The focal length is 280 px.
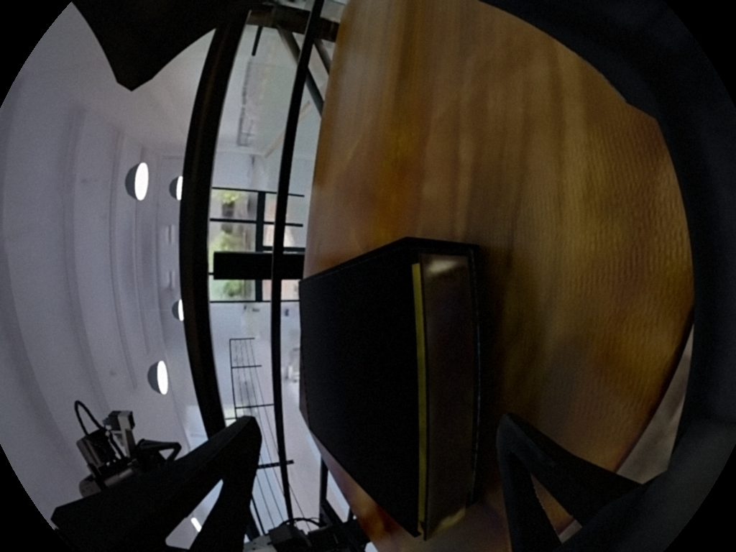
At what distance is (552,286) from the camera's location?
0.139m

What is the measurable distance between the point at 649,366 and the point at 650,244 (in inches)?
2.37

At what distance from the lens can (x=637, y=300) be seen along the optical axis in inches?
3.62

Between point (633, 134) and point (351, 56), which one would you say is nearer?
point (633, 134)

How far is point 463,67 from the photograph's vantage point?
185 mm

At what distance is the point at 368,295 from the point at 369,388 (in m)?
0.069

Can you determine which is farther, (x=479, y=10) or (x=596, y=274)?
(x=479, y=10)

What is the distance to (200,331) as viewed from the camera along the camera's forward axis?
1.843ft

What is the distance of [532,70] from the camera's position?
0.130m

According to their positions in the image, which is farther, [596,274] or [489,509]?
[489,509]

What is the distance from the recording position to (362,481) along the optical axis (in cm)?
20.3

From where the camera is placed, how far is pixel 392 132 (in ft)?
0.937

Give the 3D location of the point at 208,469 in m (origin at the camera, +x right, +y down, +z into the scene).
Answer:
(-0.044, 0.053, 0.054)

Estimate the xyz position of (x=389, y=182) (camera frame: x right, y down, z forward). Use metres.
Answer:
(0.023, -0.102, 0.294)

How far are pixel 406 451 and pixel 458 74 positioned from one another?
0.970ft

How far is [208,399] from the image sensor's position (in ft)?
1.977

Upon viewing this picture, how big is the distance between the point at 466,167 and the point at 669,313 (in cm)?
17.2

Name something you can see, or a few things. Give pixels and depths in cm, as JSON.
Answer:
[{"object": "black box", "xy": [400, 342], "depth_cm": 16.0}]
